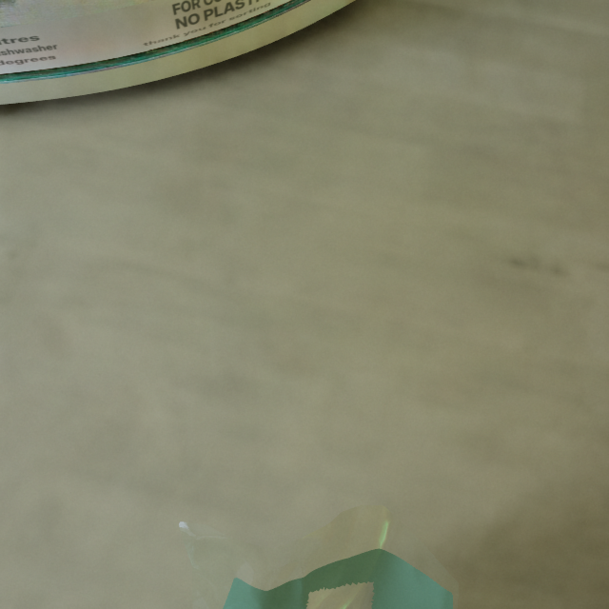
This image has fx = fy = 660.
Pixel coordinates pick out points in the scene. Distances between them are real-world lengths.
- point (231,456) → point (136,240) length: 80mm
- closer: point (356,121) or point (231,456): point (231,456)
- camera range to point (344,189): 229mm
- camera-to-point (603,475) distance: 193mm
